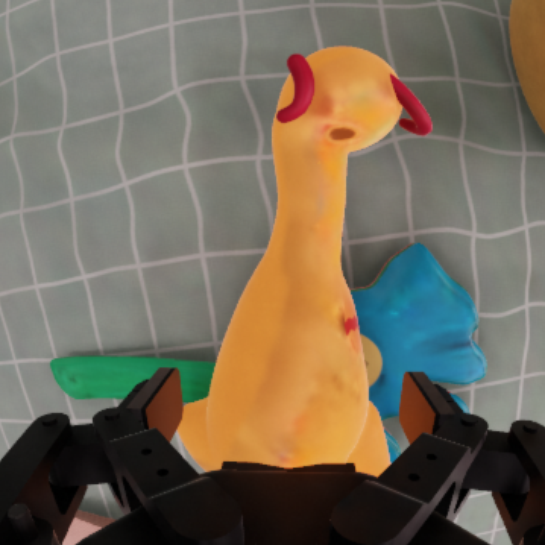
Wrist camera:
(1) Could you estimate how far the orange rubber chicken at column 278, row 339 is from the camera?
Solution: About 5.8in
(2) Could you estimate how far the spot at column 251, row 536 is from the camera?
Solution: About 2.3in
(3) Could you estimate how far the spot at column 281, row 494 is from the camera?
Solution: About 2.8in
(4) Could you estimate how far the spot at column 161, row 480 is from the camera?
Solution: About 2.6in
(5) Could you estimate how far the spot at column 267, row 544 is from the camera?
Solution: About 2.2in
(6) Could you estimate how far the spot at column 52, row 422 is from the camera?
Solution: About 3.7in
